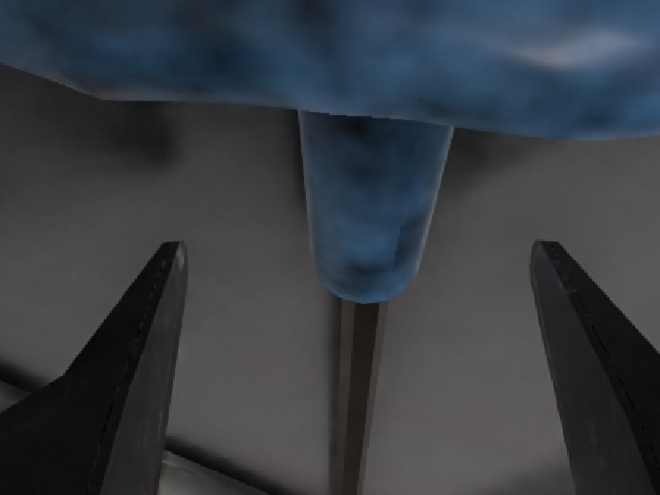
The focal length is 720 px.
the spot at column 253, row 366 to the spot at column 199, row 118 depth separation:
6.4 cm.
dist the spot at column 547, row 193 to the spot at column 253, row 81:
7.1 cm.
the spot at column 253, row 81 vs the spot at column 510, row 425 nearer:
The spot at column 253, row 81.
nearer of the spot at column 350, row 444 and the spot at column 547, row 193:
The spot at column 547, row 193.
